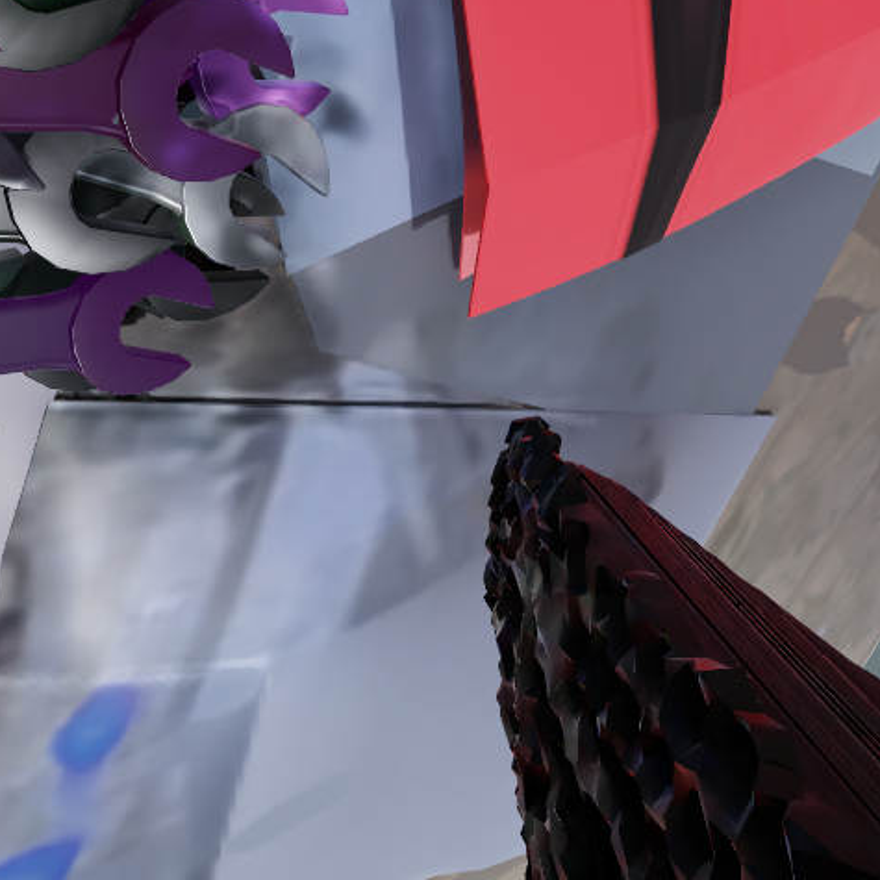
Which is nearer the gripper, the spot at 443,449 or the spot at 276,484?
the spot at 276,484
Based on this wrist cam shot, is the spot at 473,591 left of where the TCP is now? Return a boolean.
false
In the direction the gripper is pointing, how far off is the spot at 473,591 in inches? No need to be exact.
5 inches
